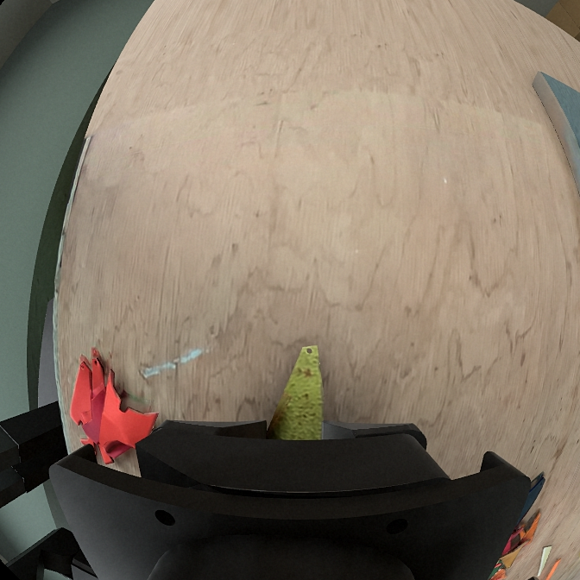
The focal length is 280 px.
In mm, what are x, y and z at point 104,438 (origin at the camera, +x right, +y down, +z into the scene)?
(-126, 101, 145)

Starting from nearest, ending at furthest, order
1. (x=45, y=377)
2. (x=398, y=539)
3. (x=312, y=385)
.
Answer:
(x=398, y=539)
(x=312, y=385)
(x=45, y=377)

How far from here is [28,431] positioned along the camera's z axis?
0.344 m

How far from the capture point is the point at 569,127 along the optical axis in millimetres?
133

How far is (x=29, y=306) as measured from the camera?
931mm

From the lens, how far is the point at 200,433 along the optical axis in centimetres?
6.3

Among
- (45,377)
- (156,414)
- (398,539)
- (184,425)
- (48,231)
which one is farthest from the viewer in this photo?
(48,231)

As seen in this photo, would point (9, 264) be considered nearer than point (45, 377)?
No

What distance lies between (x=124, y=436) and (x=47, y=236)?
132.7 cm

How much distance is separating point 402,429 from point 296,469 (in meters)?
0.030

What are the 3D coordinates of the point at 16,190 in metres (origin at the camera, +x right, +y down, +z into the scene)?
(-1.532, -0.533, 0.973)

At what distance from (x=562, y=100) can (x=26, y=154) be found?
81.78 inches

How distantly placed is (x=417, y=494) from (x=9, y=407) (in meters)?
1.927

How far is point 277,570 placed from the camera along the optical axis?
0.086 ft

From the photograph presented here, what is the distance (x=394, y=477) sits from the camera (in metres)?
0.043

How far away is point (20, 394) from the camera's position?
3.012ft

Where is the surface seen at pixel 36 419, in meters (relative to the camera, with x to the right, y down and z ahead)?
(-0.554, 0.286, 0.393)

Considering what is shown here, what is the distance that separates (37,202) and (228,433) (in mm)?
1595

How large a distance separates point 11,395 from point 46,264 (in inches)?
31.66

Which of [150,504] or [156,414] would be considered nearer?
[150,504]

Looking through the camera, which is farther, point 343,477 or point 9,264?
point 9,264

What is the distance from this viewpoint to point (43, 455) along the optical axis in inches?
15.37

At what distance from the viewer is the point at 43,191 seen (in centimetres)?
95.9
